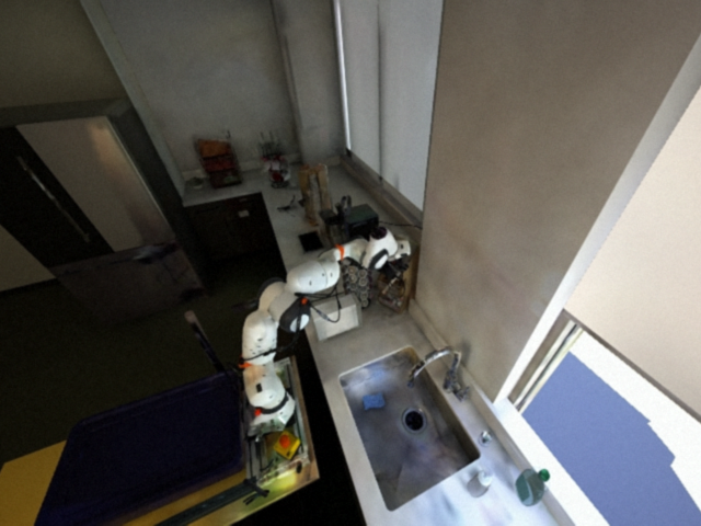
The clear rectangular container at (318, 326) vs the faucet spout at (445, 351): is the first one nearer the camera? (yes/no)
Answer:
no
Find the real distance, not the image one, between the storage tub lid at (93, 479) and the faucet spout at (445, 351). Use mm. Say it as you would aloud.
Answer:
one thousand three hundred twelve millimetres
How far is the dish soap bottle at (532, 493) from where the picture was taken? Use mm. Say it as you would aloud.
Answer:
eight hundred sixty-four millimetres
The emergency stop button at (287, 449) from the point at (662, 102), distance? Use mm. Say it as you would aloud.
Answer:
one thousand four hundred forty-six millimetres
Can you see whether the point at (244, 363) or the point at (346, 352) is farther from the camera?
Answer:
the point at (346, 352)
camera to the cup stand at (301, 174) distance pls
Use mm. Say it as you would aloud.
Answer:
two thousand two hundred twenty-one millimetres
